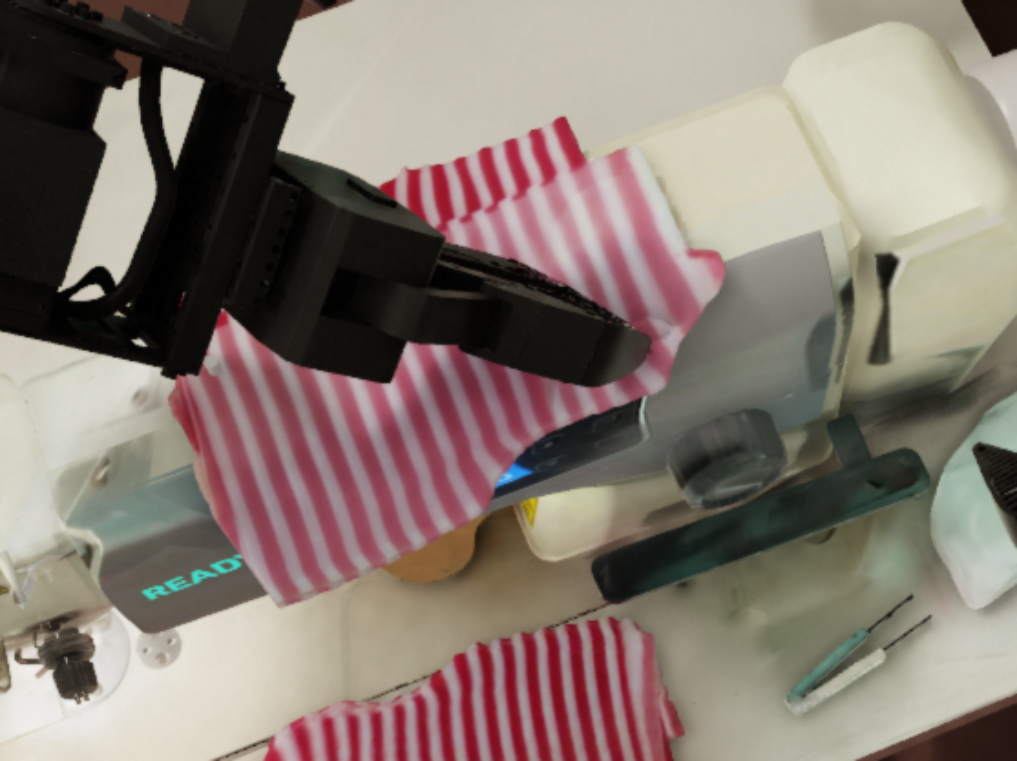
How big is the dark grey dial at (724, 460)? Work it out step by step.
Actual span: about 5.6 cm
Edge pixels: (675, 485), (779, 433)
Span in the image = sqrt((779 - 675)^2 + (485 - 433)^2) = 116 px
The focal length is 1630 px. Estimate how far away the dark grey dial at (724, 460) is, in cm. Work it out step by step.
Depth = focal length * actual span / span in the image = 1630 * 5.6 / 116 = 78.7 cm
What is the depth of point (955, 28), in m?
1.00
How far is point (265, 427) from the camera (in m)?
0.68
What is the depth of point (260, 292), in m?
0.53
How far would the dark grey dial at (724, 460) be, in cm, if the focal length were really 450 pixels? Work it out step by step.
Depth = focal length * actual span / span in the image = 450 * 5.6 / 116 = 21.7 cm
